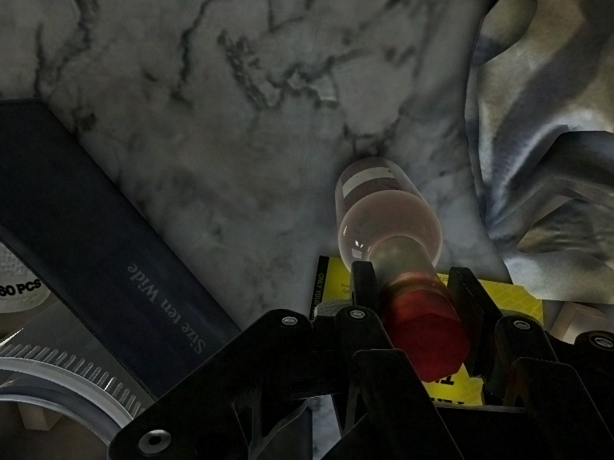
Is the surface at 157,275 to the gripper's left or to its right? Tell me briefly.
Easy: left.
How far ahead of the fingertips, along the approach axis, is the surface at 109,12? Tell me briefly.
Around 13.9cm forward.
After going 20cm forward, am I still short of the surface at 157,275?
No.
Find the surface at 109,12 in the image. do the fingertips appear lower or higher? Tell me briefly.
In the image, the fingertips appear lower than the surface at 109,12.
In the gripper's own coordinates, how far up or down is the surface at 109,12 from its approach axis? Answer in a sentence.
Move 10.7cm up.
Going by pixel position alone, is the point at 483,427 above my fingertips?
No.
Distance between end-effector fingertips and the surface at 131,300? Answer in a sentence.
The fingertips are 15.3cm from the surface at 131,300.
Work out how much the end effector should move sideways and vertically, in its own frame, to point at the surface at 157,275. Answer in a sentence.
Go 13.5cm left and 4.6cm down.
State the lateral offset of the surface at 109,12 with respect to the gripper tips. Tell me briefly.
Estimate: 16.2cm left.
